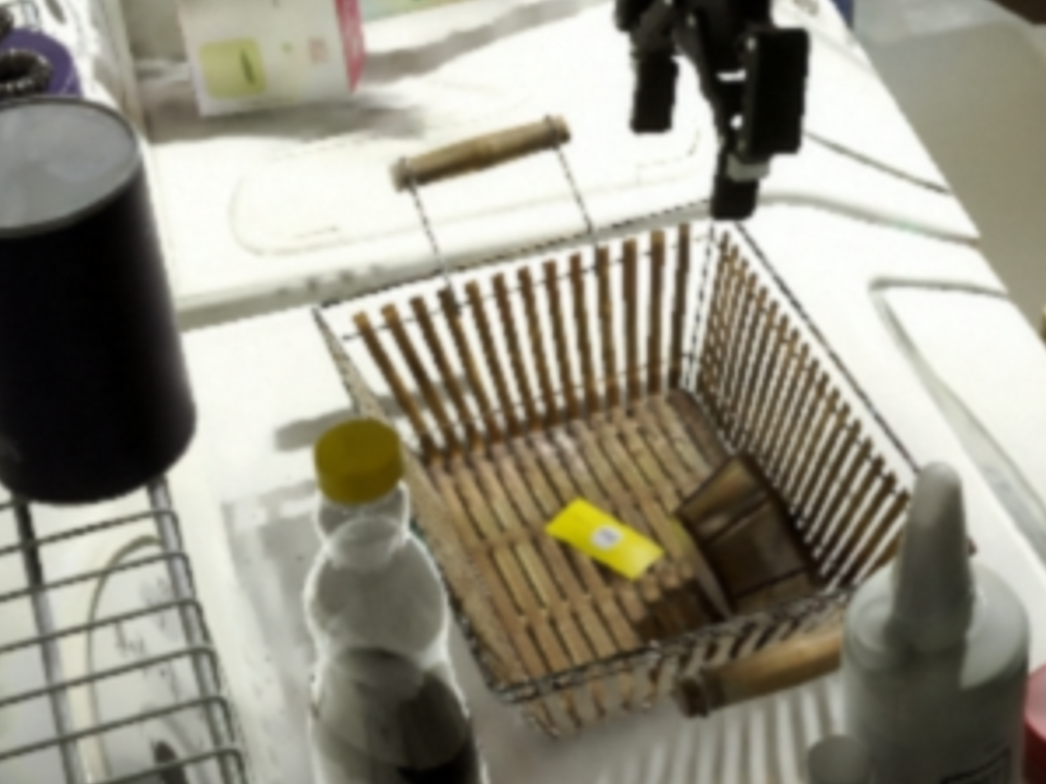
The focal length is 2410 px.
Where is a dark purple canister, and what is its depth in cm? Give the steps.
Pixel: (1, 229)
Endpoints: (9, 102), (108, 500)
Size in pixels = √((108 − 9)² + (500 − 102)²) = 410 px
Actual size ≈ 15.9 cm
Depth = focal length × actual size / size in pixels = 2410 × 15.9 / 410 = 93.5 cm
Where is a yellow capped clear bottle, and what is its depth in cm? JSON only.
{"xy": [411, 719], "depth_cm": 110.7}
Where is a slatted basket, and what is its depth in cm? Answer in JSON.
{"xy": [449, 547], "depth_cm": 130.3}
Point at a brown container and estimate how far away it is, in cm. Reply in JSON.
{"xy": [736, 544], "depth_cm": 124.8}
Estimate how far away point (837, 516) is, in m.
1.353
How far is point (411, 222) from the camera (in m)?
1.581
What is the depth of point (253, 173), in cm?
163.2
